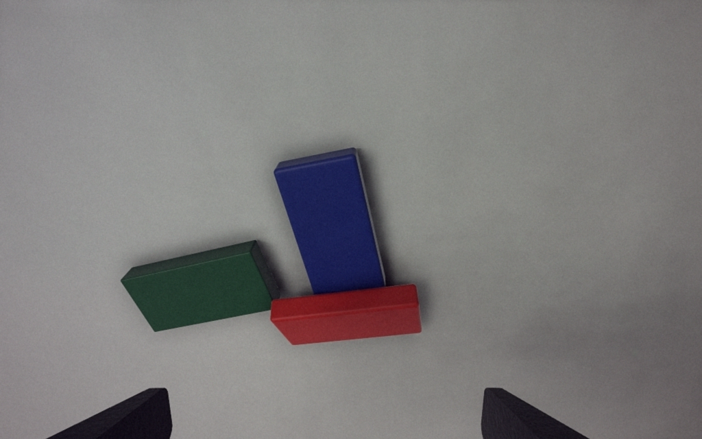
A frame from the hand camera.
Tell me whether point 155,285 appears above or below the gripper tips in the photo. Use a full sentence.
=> In the photo, point 155,285 is above the gripper tips.
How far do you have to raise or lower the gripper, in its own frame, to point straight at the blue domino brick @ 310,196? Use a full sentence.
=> In end-effector coordinates, the vertical delta from the gripper's pointing axis to the blue domino brick @ 310,196 is 0.032 m up.
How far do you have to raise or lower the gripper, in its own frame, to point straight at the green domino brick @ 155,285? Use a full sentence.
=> In end-effector coordinates, the vertical delta from the gripper's pointing axis to the green domino brick @ 155,285 is 0.003 m up.
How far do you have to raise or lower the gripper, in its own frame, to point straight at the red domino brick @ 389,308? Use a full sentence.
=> In end-effector coordinates, the vertical delta from the gripper's pointing axis to the red domino brick @ 389,308 is 0.001 m up.
